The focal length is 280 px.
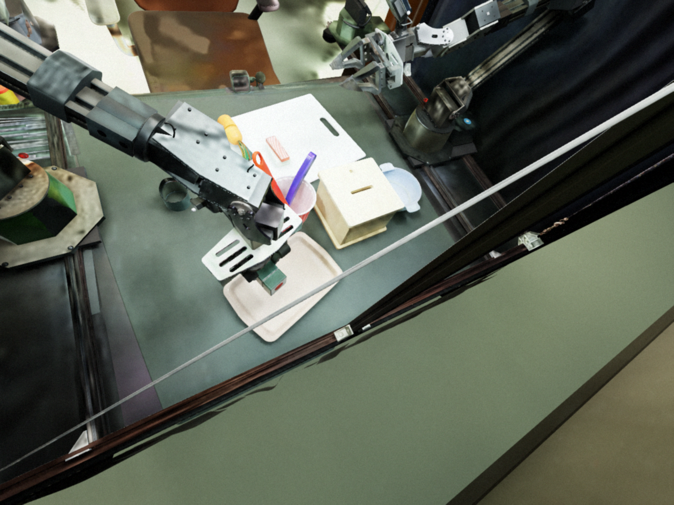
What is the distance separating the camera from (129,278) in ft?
1.732

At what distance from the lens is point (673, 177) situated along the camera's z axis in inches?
20.97

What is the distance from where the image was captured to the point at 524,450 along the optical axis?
123.0cm

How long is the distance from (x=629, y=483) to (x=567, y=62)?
1.248 metres

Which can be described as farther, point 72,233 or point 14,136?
point 14,136

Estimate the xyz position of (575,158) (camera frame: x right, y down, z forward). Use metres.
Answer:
(0.126, -0.050, 0.147)

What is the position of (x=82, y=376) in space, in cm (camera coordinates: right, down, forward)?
(-39.9, 19.5, 43.6)

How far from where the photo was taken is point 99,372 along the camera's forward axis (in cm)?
45.4

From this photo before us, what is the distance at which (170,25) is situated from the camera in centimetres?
110.0

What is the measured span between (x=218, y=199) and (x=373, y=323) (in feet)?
1.349

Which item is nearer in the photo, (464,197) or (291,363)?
(291,363)

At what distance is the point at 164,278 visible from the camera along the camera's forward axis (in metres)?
0.542

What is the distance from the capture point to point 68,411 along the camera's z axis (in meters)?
0.430

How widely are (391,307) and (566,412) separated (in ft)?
5.232

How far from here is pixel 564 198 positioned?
157mm

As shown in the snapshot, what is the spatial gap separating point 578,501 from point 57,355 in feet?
4.761

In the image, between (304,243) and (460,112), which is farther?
(460,112)
